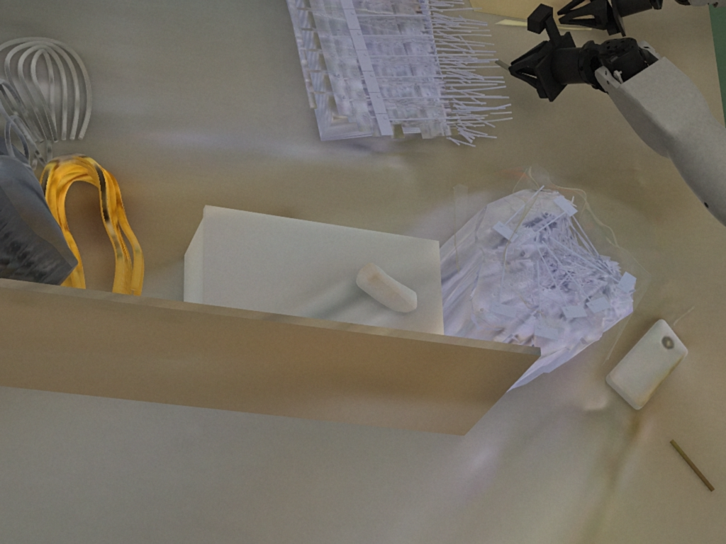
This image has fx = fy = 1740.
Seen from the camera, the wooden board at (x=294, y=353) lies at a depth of 2.3 meters.
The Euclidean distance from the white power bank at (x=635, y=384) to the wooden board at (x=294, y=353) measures 0.6 meters.
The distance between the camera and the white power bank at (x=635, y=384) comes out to 2.7 meters.
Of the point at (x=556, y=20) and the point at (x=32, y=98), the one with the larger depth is the point at (x=556, y=20).
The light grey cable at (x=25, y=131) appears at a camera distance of 2.5 meters.
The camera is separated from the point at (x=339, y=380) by 2.4 meters.
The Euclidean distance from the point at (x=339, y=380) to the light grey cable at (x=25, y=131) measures 0.6 meters.
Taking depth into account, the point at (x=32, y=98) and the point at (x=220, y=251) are 0.4 meters apart.
